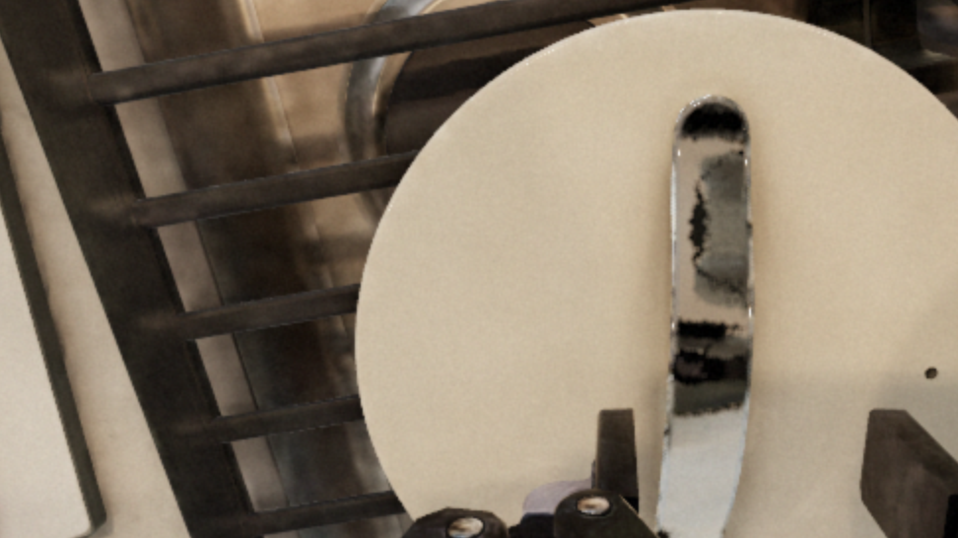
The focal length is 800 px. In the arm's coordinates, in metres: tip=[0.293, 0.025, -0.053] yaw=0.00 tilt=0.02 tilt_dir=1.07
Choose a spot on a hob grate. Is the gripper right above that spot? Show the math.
Hob grate: at (119, 205)
Spot straight below the gripper: (716, 374)
Gap right in the picture ≈ -0.169 m
Gap up in the picture ≈ 0.039 m
Picture right, in the arm's axes = (cos(yaw), sin(yaw)) = (cos(0.00), sin(0.00)) = (1.000, 0.000)
Picture up, in the arm's axes = (-sin(yaw), cos(yaw)) = (0.000, 1.000)
Move = gap right × picture right + gap up × picture up = -0.169 × (1.000, 0.000) + 0.039 × (0.000, 1.000) = (-0.169, 0.039) m
New position = tip + move = (0.293, 0.025) + (-0.169, 0.039) = (0.124, 0.064) m
Length of the move = √((-0.169)² + 0.039²) = 0.173 m
Lined up (within 0.02 m)? 0.173 ≥ 0.02, so no
